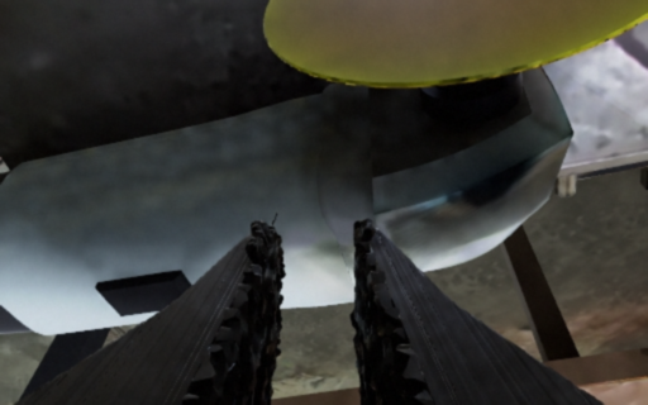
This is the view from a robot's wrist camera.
How far to go forward till I'm level with the surface at column 44, row 171 in m? Answer in a sentence.
Ignoring sideways offset, the surface at column 44, row 171 is ahead of the fingertips along the approach axis by 0.089m.
Gripper pointing at the surface at column 149, row 222 with under 0.04m of offset from its axis? Reply YES or NO.
NO
What is the fingertip distance to the surface at column 584, row 20 in m? Answer in a sentence.
Measured at the fingertips, my distance to the surface at column 584, row 20 is 0.065m.
Does the surface at column 44, row 171 appear on the right-hand side relative to the gripper? Reply YES or NO.
NO
